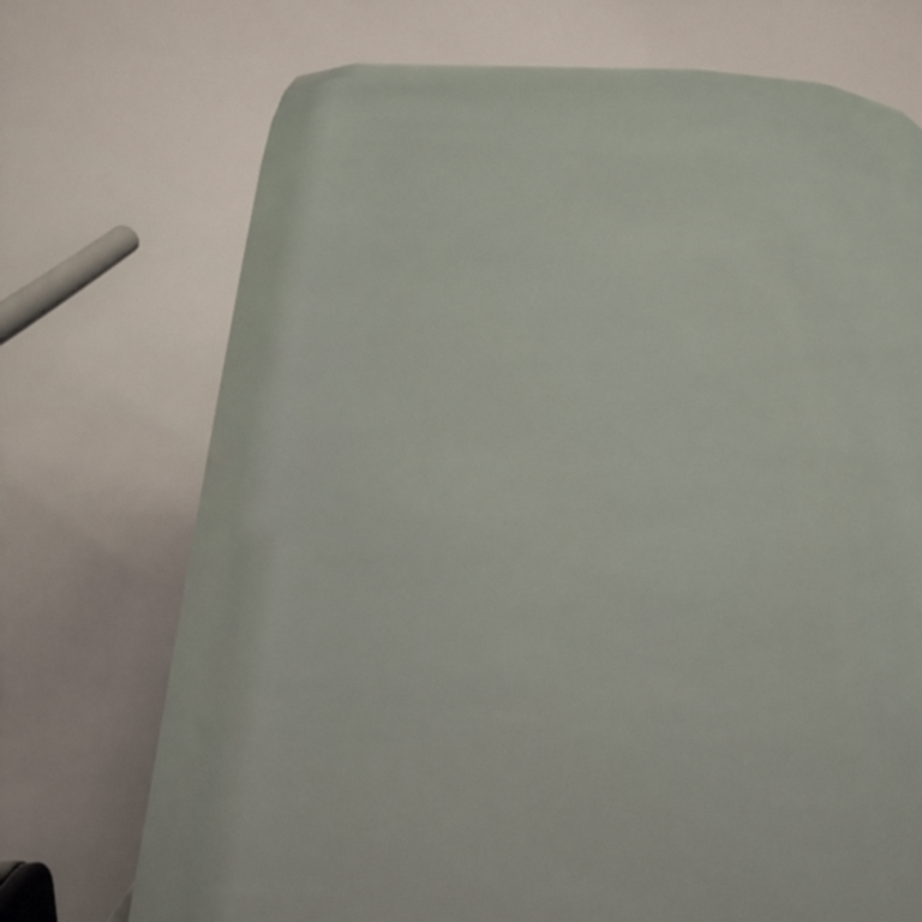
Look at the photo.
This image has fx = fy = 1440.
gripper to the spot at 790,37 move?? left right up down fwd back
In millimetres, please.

right 59 mm, then up 91 mm, then forward 403 mm

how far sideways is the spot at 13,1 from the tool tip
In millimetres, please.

left 117 mm

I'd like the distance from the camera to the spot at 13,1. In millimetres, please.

278 mm

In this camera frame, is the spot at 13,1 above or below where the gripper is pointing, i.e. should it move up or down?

up

